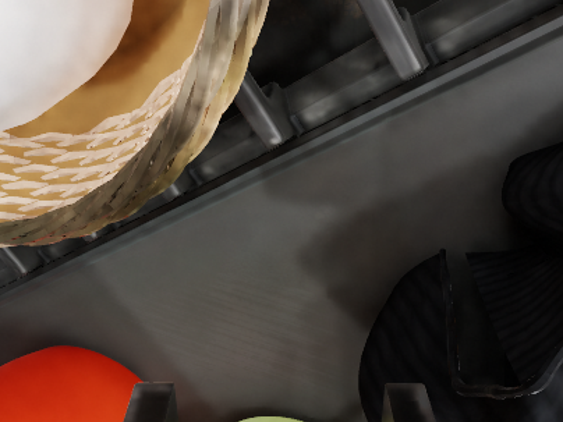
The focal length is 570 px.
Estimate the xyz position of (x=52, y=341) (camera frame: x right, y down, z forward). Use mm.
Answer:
(-133, 76, 337)

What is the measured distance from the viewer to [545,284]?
0.614ft

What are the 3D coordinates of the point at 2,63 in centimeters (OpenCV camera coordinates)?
(-5.9, -3.1, 12.0)

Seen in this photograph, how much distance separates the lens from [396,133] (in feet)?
0.698

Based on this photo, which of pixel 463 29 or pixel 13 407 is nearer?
pixel 463 29

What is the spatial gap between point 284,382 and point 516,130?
174mm

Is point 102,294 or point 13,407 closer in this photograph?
point 13,407

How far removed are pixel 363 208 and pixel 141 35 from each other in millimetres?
108

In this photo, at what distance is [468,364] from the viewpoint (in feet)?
0.856

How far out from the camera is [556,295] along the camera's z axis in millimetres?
175

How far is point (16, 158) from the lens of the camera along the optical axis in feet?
0.653

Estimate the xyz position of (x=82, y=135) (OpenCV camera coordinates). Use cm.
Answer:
(-6.7, -2.6, 19.5)

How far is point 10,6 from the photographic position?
0.115 m

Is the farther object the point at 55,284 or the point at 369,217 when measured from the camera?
the point at 55,284

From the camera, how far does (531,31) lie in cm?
17.9

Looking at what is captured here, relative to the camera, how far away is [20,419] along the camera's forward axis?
266 millimetres

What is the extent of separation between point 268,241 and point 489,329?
0.103 meters

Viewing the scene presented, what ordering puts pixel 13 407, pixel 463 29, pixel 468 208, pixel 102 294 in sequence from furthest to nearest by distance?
pixel 102 294 > pixel 13 407 > pixel 468 208 > pixel 463 29

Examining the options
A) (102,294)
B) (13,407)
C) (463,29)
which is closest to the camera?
(463,29)

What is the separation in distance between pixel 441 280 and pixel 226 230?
9.6 cm

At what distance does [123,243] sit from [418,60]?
16.3 centimetres

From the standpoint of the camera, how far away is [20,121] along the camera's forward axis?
14.9 centimetres

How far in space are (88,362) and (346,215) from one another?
17.2 cm
